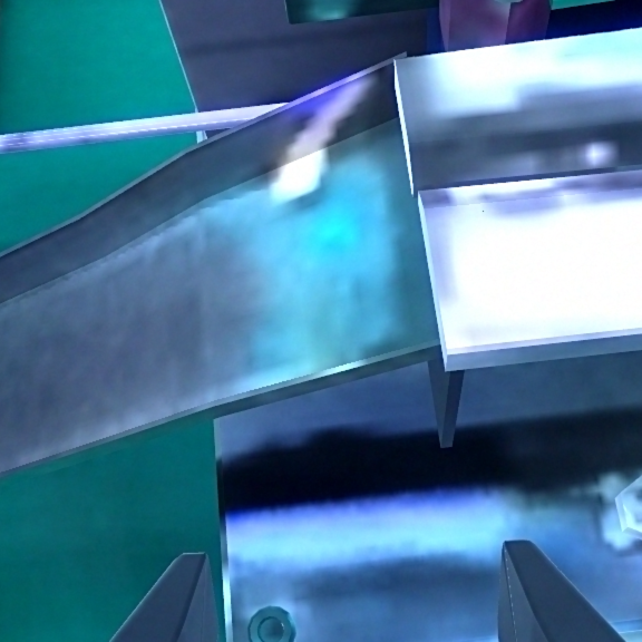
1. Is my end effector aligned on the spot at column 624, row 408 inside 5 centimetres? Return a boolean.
False
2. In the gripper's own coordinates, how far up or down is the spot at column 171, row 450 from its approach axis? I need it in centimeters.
18 centimetres down.
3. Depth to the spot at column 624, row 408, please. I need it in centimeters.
Around 26 centimetres.
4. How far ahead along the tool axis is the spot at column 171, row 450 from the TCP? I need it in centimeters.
Around 25 centimetres.
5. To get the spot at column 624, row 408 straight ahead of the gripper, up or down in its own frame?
Down.
